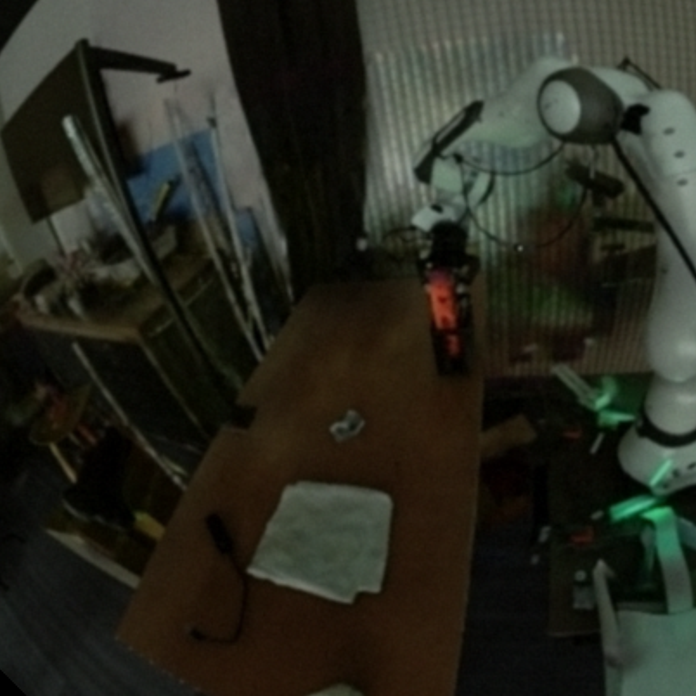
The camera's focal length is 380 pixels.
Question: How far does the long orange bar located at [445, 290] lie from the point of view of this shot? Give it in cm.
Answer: 69.5cm

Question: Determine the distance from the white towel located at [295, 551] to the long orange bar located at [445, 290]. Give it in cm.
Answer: 54.7cm

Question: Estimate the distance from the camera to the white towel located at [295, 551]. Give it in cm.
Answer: 59.7cm

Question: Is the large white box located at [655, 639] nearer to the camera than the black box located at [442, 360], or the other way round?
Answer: the large white box

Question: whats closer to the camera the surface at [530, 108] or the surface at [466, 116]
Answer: the surface at [530, 108]

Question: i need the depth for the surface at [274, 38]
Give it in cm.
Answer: 95.9cm

